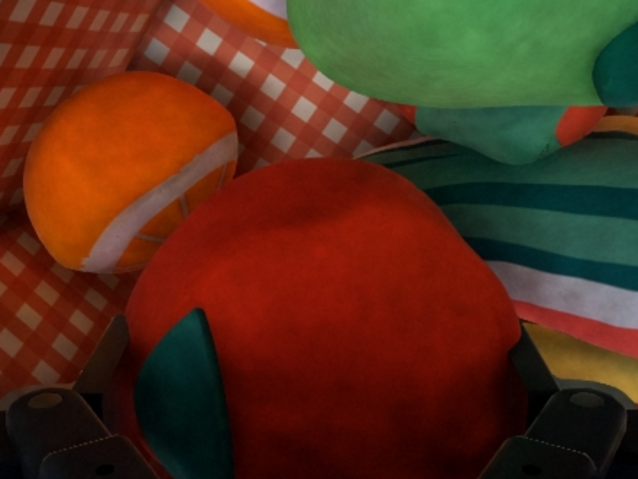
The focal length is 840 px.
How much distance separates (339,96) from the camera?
237mm

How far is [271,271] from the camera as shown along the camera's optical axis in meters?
0.14

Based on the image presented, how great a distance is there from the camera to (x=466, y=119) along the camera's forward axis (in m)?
0.19

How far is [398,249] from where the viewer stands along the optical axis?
0.480ft

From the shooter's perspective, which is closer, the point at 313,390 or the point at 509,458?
the point at 509,458

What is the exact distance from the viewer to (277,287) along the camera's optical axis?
5.40 inches

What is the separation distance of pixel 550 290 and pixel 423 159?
4.7 centimetres

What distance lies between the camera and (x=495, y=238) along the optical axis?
192mm

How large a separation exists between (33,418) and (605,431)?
0.08 m

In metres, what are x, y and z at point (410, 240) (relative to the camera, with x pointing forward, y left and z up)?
(0.149, -0.016, 0.000)

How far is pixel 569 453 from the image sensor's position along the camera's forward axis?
10.9cm

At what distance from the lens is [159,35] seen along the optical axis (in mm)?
231

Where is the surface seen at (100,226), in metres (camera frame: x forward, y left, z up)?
(0.188, 0.049, 0.003)

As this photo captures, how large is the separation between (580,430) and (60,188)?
120mm

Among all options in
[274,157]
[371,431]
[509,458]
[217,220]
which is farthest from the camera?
[274,157]

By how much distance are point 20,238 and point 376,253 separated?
11.2 centimetres

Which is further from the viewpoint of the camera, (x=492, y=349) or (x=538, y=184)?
(x=538, y=184)
